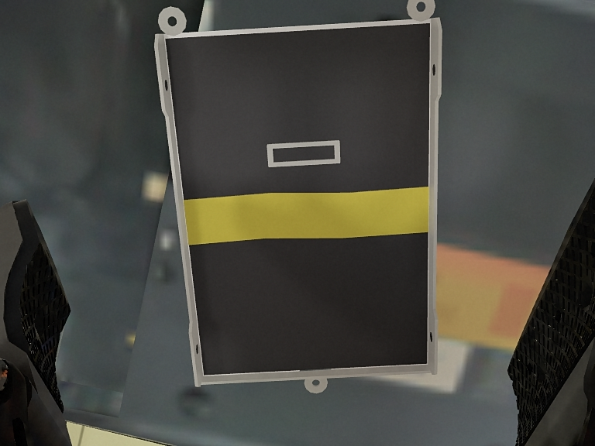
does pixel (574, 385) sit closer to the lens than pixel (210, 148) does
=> Yes.
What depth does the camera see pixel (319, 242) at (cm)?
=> 17.8 centimeters.
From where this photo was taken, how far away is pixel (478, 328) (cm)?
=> 18.8 centimeters.
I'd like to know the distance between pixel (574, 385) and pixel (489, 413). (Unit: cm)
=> 12.2 centimeters.
